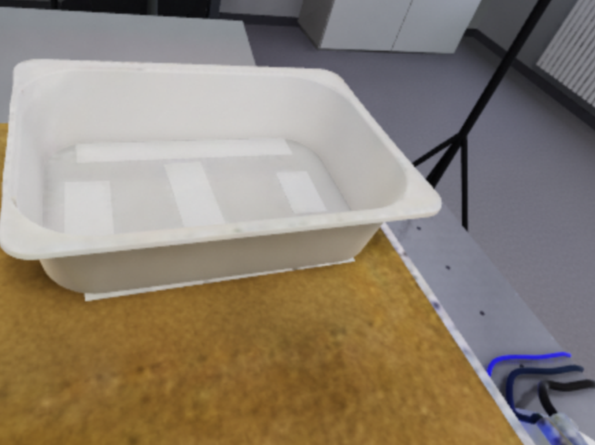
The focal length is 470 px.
[request] Can you estimate how long the white plastic bin located at x=102, y=185 is?
a: 0.904 m b: 1.948 m c: 0.420 m d: 0.195 m
[reply] c: 0.420 m
[request] So how far away from us is the white plastic bin located at x=102, y=185 in this picture?
a: 1.041 m b: 0.542 m
[reply] b: 0.542 m
